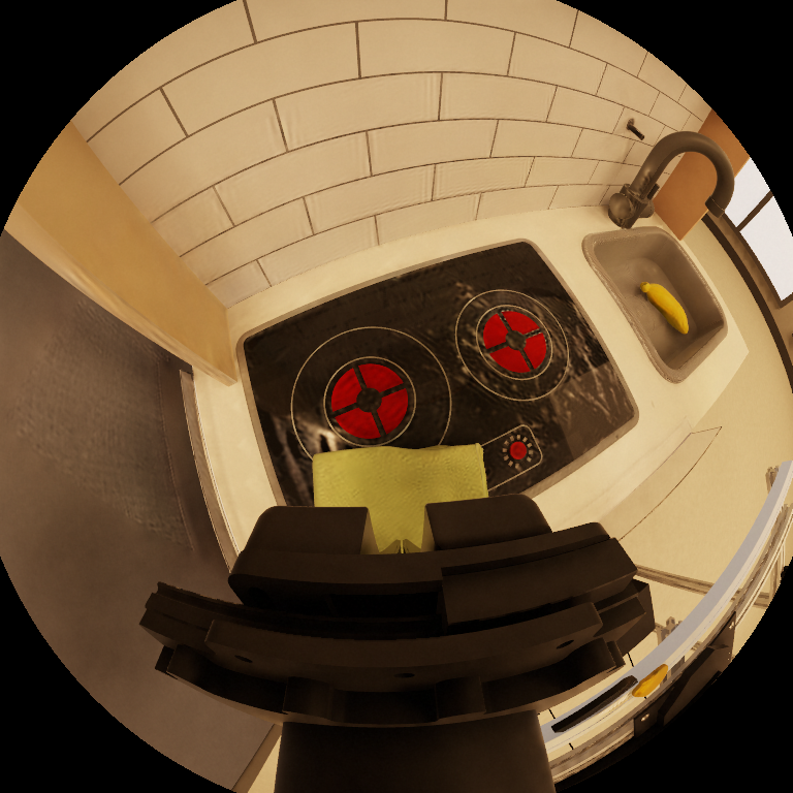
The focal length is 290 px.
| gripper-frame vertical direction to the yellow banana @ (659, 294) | up |
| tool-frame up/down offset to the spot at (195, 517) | 3.9 inches down |
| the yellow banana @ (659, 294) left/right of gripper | right |
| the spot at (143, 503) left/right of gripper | left |
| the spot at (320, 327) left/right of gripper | left |
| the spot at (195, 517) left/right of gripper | left |
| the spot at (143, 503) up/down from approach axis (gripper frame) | 1.4 inches down |
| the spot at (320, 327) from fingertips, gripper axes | 2.2 inches to the left, 3.9 inches up, 4.2 inches forward |
